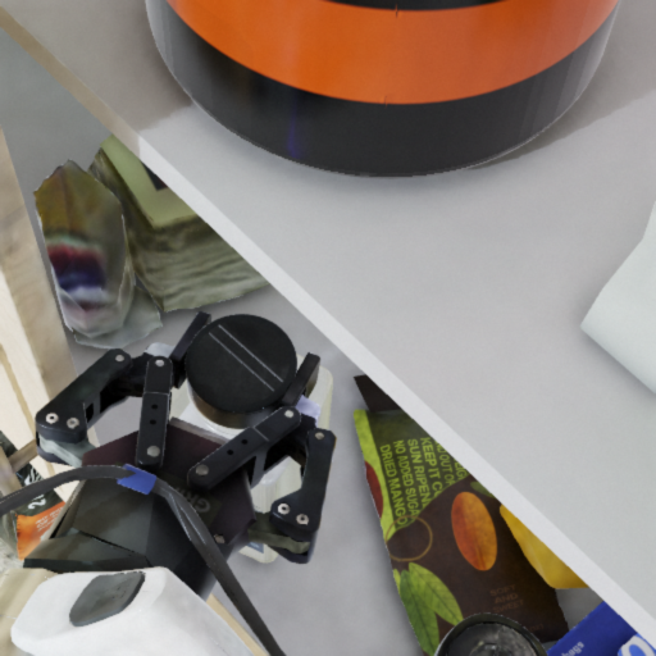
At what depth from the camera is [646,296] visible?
0.425 meters

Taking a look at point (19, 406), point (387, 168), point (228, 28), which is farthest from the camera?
point (19, 406)

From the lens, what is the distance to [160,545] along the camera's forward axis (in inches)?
20.21

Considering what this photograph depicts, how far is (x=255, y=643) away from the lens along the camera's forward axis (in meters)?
0.718

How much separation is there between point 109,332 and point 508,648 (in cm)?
36.0

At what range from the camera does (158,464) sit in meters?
0.557

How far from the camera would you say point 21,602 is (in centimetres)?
47.8

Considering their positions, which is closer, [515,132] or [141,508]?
[515,132]

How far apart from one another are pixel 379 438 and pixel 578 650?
185 mm

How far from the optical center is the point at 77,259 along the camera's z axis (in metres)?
0.759

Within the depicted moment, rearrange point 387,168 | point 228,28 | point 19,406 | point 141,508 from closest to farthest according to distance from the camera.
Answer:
point 228,28 < point 387,168 < point 141,508 < point 19,406

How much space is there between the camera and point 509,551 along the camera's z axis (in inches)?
28.71

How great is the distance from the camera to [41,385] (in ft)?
2.001

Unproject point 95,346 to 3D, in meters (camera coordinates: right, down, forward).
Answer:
(-0.149, 0.012, 0.803)

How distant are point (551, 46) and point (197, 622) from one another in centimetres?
24.0

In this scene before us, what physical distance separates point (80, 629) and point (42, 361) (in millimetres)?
173

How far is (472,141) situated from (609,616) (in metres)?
0.297

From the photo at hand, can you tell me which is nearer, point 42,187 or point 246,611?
point 246,611

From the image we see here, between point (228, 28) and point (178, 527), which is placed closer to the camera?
point (228, 28)

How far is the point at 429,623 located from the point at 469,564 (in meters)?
0.041

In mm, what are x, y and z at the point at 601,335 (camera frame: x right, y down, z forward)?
(99, 3, 454)

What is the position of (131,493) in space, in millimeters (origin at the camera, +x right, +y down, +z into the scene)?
(-82, 69, 521)

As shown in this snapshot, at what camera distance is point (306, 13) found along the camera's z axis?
0.411 m
